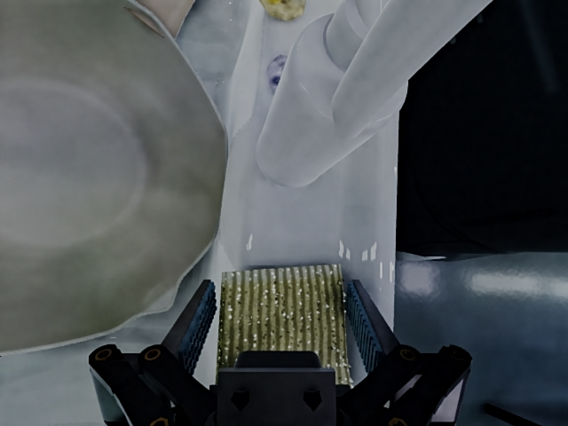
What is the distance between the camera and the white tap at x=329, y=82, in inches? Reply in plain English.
The camera sees the white tap at x=329, y=82 at a depth of 4.2 inches.
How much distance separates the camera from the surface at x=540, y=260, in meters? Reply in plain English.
Along the camera's viewing axis, the surface at x=540, y=260 is 0.856 meters out.
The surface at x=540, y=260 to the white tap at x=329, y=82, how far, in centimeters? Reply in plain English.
The actual distance between the surface at x=540, y=260 and the white tap at x=329, y=82 is close to 108.6 centimeters.
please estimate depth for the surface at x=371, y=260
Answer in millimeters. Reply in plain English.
The estimated depth of the surface at x=371, y=260 from the camera is 194 millimeters.
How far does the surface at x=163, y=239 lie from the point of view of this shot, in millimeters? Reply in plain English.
From the lens, the surface at x=163, y=239 is about 325 millimeters away.
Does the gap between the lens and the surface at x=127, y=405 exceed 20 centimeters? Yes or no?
no
